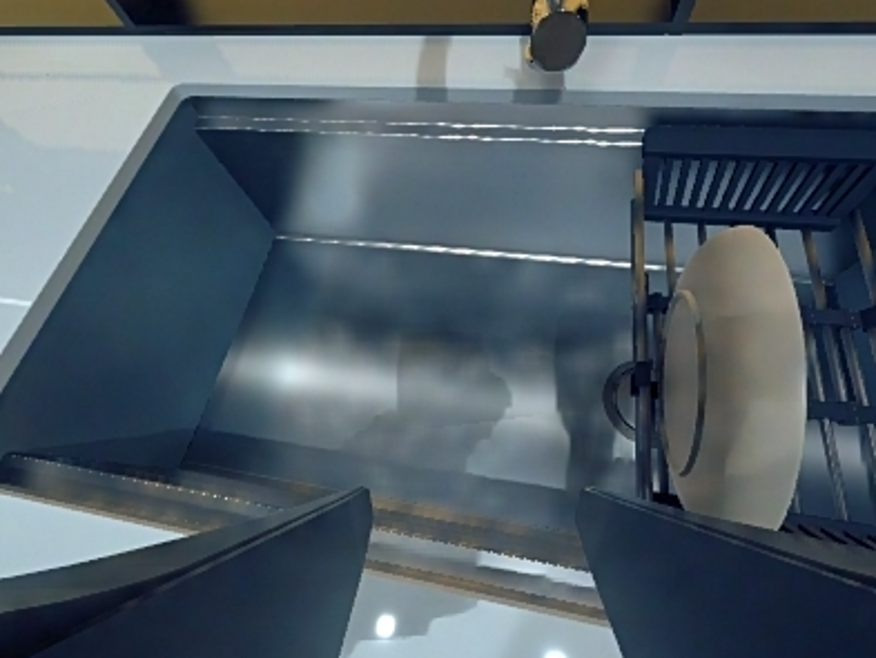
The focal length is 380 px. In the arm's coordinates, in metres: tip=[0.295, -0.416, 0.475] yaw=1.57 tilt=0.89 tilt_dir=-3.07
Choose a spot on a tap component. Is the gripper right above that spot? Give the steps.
Tap component: pixel (549, 23)
Where the gripper would land: (489, 503)
Gap right in the picture ≈ 0.058 m
Gap up in the picture ≈ 0.326 m
Picture right, in the arm's axes = (cos(yaw), sin(yaw)) = (cos(1.57), sin(1.57)) = (0.001, 1.000)
Picture up, in the arm's axes = (-sin(yaw), cos(yaw)) = (-1.000, 0.001)
Move = gap right * picture right + gap up * picture up = 0.058 * (0.001, 1.000) + 0.326 * (-1.000, 0.001) = (-0.326, 0.058) m
Goal = tip + move = (0.295, -0.416) + (-0.326, 0.058) = (-0.031, -0.358) m
Length of the move = sqrt((-0.326)^2 + 0.058^2) = 0.331 m
Lined up (within 0.02 m)? 0.331 >= 0.02, so no
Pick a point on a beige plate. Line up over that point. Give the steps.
Beige plate: pixel (718, 393)
Where the gripper would land: (489, 503)
Gap right in the picture ≈ 0.113 m
Gap up in the picture ≈ 0.048 m
Picture right, in the arm's axes = (cos(yaw), sin(yaw)) = (cos(1.57), sin(1.57)) = (0.001, 1.000)
Picture up, in the arm's axes = (-sin(yaw), cos(yaw)) = (-1.000, 0.001)
Move = gap right * picture right + gap up * picture up = 0.113 * (0.001, 1.000) + 0.048 * (-1.000, 0.001) = (-0.048, 0.113) m
Goal = tip + move = (0.295, -0.416) + (-0.048, 0.113) = (0.247, -0.303) m
Length of the move = sqrt((-0.048)^2 + 0.113^2) = 0.123 m
Lined up to begin with (within 0.02 m)? 0.123 >= 0.02, so no
